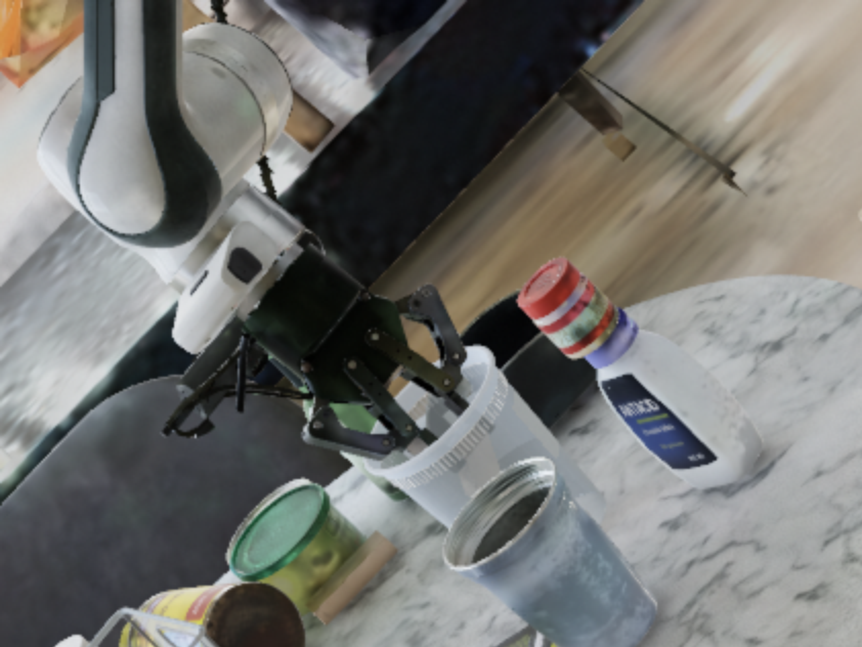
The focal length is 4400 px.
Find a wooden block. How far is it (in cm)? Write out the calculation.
Pixel: (373, 555)
Edges: (315, 615), (387, 540)
Size in pixels = √((387 − 315)² + (615 − 540)²) = 104 px
Physical size ≈ 7.5 cm
Depth = focal length × physical size / size in pixels = 4400 × 7.5 / 104 = 317.3 cm
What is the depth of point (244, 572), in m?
3.17
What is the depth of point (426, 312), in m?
2.96
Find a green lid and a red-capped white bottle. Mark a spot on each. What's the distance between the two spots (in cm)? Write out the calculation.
Green lid: at (275, 551), depth ≈ 316.5 cm
Red-capped white bottle: at (701, 435), depth ≈ 287.2 cm
Offset in the image plane ≈ 32.3 cm
Depth offset = 316.5 − 287.2 = 29.3 cm
Distance = √(offset in the image plane² + depth offset²) = √(32.3² + 29.3²) = 43.6 cm
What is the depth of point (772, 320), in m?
3.04
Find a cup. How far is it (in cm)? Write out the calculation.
Pixel: (605, 615)
Edges: (474, 495), (650, 624)
Size in pixels = √((650 − 474)² + (624 − 495)²) = 218 px
Physical size ≈ 14.3 cm
Depth = focal length × physical size / size in pixels = 4400 × 14.3 / 218 = 288.6 cm
